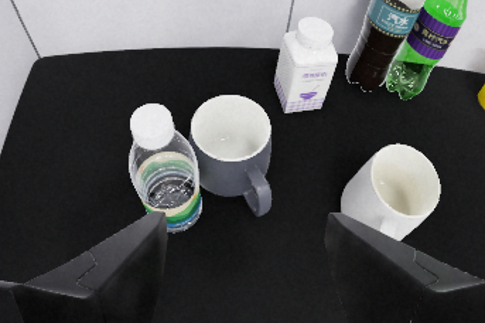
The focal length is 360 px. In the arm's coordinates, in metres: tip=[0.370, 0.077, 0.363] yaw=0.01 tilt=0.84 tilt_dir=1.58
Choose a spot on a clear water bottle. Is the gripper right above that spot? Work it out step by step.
Clear water bottle: pixel (161, 169)
Where the gripper would land: (225, 309)
Offset right in the picture ≈ -0.053 m
Offset up in the picture ≈ 0.092 m
Picture right, in the arm's axes = (cos(yaw), sin(yaw)) = (cos(0.01), sin(0.01)) = (1.000, 0.010)
Picture up, in the arm's axes = (-sin(yaw), cos(yaw)) = (-0.010, 1.000)
Move = offset right × picture right + offset up × picture up = -0.053 × (1.000, 0.010) + 0.092 × (-0.010, 1.000) = (-0.054, 0.091) m
Goal = tip + move = (0.370, 0.077) + (-0.054, 0.091) = (0.316, 0.168) m
Distance to move = √((-0.054)² + 0.091²) = 0.106 m
Lined up (within 0.02 m)? 0.106 ≥ 0.02, so no
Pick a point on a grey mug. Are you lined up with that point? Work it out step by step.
Grey mug: pixel (234, 128)
Where the gripper would land: (225, 309)
Offset right in the picture ≈ 0.008 m
Offset up in the picture ≈ 0.209 m
Picture right, in the arm's axes = (cos(yaw), sin(yaw)) = (cos(0.01), sin(0.01)) = (1.000, 0.010)
Picture up, in the arm's axes = (-sin(yaw), cos(yaw)) = (-0.010, 1.000)
Move = offset right × picture right + offset up × picture up = 0.008 × (1.000, 0.010) + 0.209 × (-0.010, 1.000) = (0.006, 0.209) m
Goal = tip + move = (0.370, 0.077) + (0.006, 0.209) = (0.376, 0.286) m
Distance to move = √(0.006² + 0.209²) = 0.209 m
Lined up (within 0.02 m)? 0.209 ≥ 0.02, so no
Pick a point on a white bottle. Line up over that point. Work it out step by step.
White bottle: pixel (310, 46)
Where the gripper would land: (225, 309)
Offset right in the picture ≈ 0.090 m
Offset up in the picture ≈ 0.262 m
Picture right, in the arm's axes = (cos(yaw), sin(yaw)) = (cos(0.01), sin(0.01)) = (1.000, 0.010)
Picture up, in the arm's axes = (-sin(yaw), cos(yaw)) = (-0.010, 1.000)
Move = offset right × picture right + offset up × picture up = 0.090 × (1.000, 0.010) + 0.262 × (-0.010, 1.000) = (0.087, 0.263) m
Goal = tip + move = (0.370, 0.077) + (0.087, 0.263) = (0.457, 0.340) m
Distance to move = √(0.087² + 0.263²) = 0.277 m
Lined up before moving (within 0.02 m)? 0.277 ≥ 0.02, so no
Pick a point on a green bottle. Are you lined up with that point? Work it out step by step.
Green bottle: pixel (446, 17)
Where the gripper would land: (225, 309)
Offset right in the picture ≈ 0.254 m
Offset up in the picture ≈ 0.283 m
Picture right, in the arm's axes = (cos(yaw), sin(yaw)) = (cos(0.01), sin(0.01)) = (1.000, 0.010)
Picture up, in the arm's axes = (-sin(yaw), cos(yaw)) = (-0.010, 1.000)
Move = offset right × picture right + offset up × picture up = 0.254 × (1.000, 0.010) + 0.283 × (-0.010, 1.000) = (0.251, 0.286) m
Goal = tip + move = (0.370, 0.077) + (0.251, 0.286) = (0.621, 0.363) m
Distance to move = √(0.251² + 0.286²) = 0.381 m
Lined up (within 0.02 m)? 0.381 ≥ 0.02, so no
